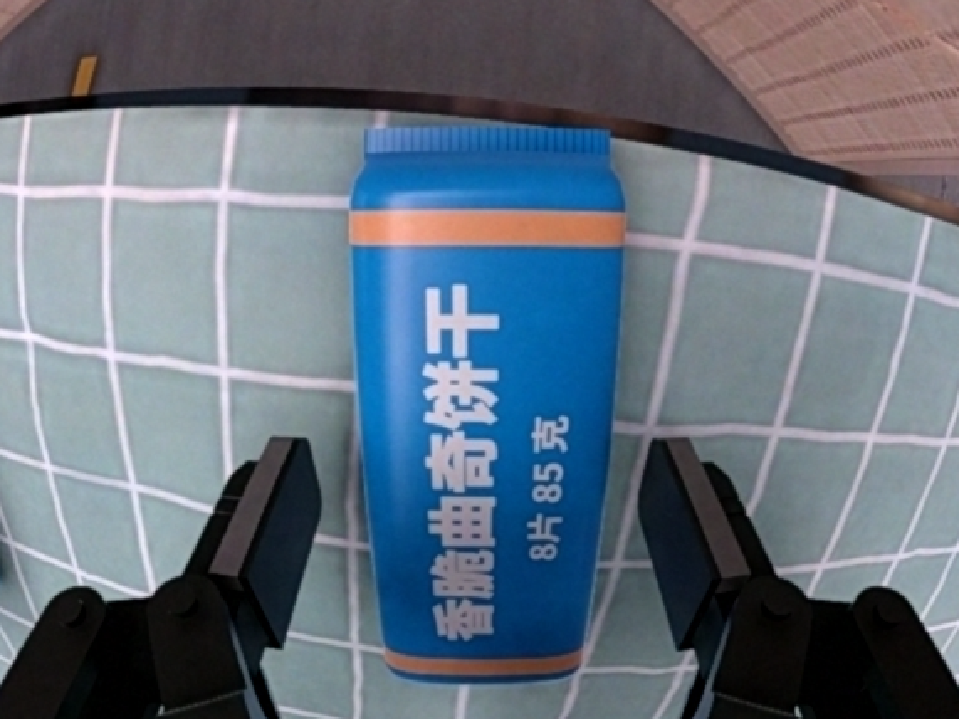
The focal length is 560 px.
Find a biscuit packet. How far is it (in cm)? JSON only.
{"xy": [462, 414], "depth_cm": 10.4}
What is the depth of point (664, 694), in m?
0.169
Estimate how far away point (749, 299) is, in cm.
13.3
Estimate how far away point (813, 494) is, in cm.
14.7
